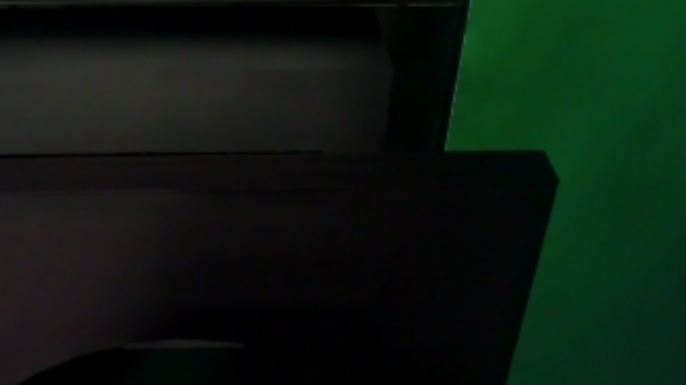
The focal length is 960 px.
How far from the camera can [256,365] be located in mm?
200

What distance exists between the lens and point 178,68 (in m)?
0.15

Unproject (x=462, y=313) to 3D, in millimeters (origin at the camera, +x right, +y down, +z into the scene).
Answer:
(15, 16, 125)

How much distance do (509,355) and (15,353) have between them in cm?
6.5

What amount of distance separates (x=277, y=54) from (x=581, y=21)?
0.09 meters

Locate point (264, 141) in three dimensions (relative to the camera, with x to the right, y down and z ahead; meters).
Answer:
(-0.013, -0.008, 0.156)

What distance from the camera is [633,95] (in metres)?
0.23

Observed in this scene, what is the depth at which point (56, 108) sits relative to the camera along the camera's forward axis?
148mm

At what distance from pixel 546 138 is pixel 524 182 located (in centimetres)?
12.6

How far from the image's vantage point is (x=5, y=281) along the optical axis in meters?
0.11

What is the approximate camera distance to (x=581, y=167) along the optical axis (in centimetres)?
24.2

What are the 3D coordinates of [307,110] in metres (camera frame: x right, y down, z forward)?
(-0.006, -0.013, 0.154)

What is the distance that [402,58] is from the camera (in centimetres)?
17.8

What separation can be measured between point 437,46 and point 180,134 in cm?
4.3

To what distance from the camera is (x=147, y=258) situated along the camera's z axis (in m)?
0.11

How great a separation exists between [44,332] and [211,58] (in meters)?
0.05

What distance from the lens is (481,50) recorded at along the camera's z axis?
218 millimetres

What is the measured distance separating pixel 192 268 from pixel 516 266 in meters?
0.04
